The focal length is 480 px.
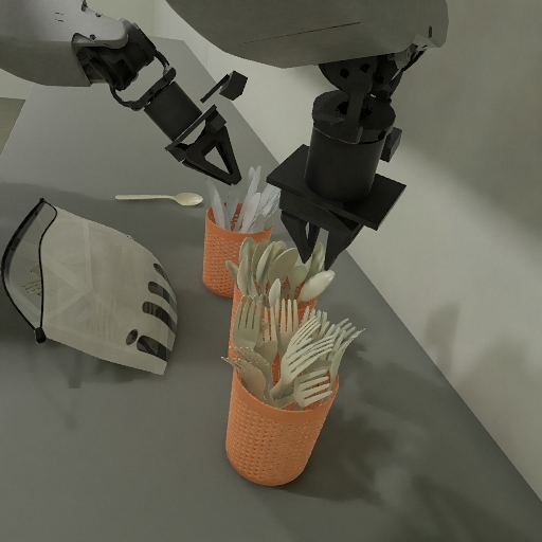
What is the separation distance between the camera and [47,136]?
42.00 inches

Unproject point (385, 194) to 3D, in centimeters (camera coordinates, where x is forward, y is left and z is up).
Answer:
(39.8, -9.6, 6.4)

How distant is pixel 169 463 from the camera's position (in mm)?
442

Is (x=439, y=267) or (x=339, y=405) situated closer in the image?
(x=339, y=405)

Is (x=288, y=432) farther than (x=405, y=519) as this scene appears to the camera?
No

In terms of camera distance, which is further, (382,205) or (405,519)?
(405,519)

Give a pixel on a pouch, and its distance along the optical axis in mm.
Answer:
(100, 281), 540 mm

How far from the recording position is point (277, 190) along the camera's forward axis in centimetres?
65.8

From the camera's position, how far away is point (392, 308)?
720mm

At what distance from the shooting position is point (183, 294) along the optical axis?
661mm

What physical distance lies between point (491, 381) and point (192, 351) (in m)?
0.34

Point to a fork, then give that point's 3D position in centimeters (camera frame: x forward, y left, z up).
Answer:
[262, 346], at (43.5, 0.8, -6.9)

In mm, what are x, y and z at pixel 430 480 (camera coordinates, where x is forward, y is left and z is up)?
(475, -159, -208)

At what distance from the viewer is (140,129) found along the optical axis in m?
1.21

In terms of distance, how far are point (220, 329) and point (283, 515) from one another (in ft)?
0.82

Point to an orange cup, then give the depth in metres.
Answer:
[249, 451], 0.418 metres

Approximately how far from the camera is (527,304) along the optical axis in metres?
0.49

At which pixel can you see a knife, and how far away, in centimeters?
(247,226), 63.9 centimeters

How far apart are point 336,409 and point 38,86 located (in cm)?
131.8

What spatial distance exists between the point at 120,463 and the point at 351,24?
39.9cm

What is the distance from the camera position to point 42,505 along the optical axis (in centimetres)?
39.0
